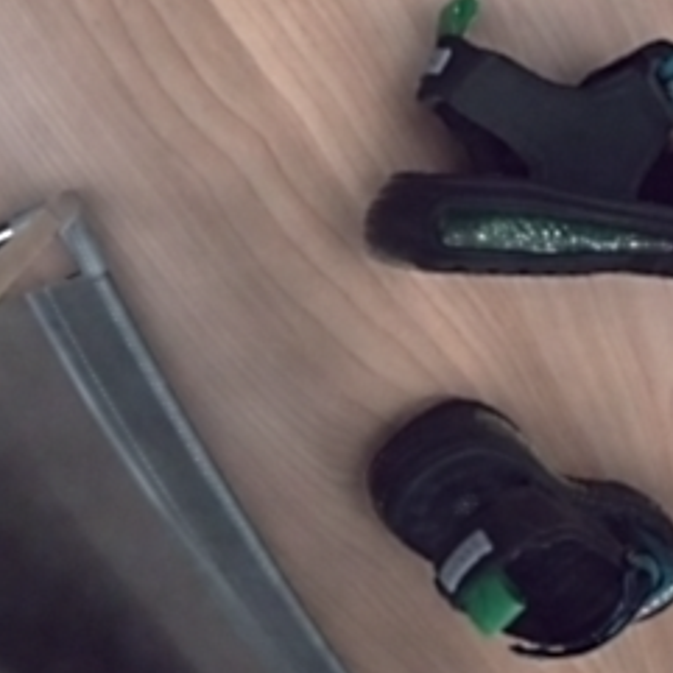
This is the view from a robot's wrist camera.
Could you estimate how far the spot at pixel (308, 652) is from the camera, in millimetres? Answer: About 363 millimetres
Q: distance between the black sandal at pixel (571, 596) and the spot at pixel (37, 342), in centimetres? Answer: About 28.5 centimetres
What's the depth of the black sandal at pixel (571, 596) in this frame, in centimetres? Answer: About 34.0 centimetres
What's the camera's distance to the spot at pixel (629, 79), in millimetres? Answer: About 194 millimetres
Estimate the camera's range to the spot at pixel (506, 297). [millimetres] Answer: About 288 millimetres
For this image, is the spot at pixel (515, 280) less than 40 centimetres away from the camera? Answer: Yes
